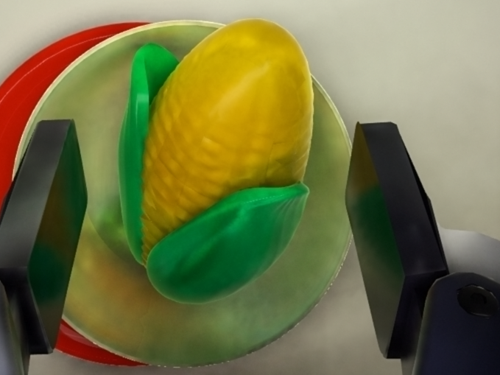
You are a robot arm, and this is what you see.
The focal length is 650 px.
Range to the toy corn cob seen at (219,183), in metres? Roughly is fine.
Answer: Roughly 0.13 m.
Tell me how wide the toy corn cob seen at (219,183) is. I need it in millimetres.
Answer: My estimate is 44 mm.
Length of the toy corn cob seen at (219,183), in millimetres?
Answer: I'd say 62 mm.
